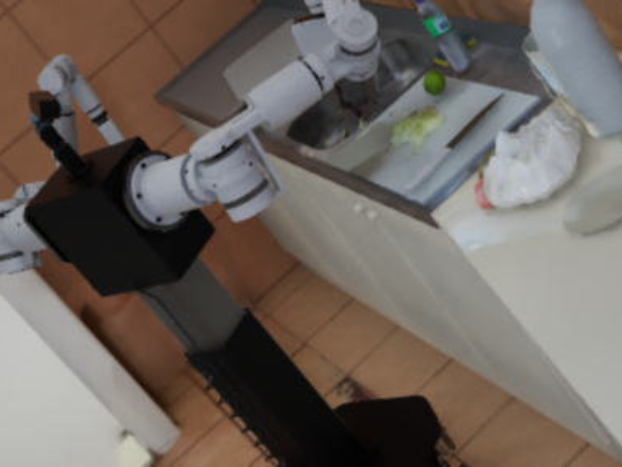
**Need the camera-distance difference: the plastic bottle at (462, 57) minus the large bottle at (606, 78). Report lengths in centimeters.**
The plastic bottle at (462, 57) is farther by 78 cm.

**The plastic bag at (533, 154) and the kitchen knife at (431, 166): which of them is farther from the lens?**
The kitchen knife lies farther out.

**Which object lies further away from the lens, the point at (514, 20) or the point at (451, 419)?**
Probably the point at (451, 419).

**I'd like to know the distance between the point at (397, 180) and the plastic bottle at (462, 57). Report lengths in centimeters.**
I'd say 44 cm.

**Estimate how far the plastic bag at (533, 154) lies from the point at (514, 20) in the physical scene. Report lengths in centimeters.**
About 73 cm apart.

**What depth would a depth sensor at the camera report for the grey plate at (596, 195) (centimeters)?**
About 248 cm from the camera.

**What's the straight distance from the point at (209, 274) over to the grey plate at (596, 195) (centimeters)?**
Roughly 100 cm.

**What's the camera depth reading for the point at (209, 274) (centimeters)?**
It's roughly 312 cm from the lens.

